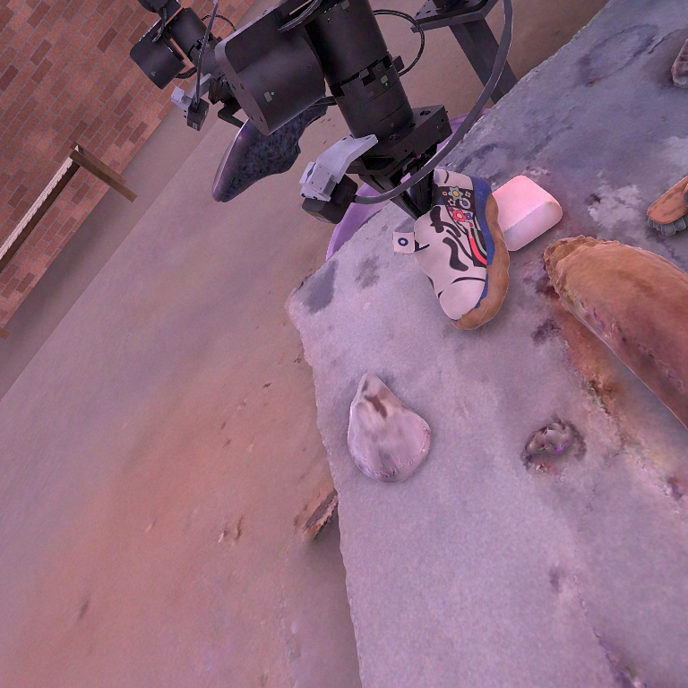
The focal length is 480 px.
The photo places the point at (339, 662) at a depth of 745 millimetres.
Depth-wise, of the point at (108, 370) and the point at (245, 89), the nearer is the point at (245, 89).
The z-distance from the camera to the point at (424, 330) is 534 millimetres.
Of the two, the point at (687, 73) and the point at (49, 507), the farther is the point at (49, 507).
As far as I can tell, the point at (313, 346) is 655 millimetres from the camera.
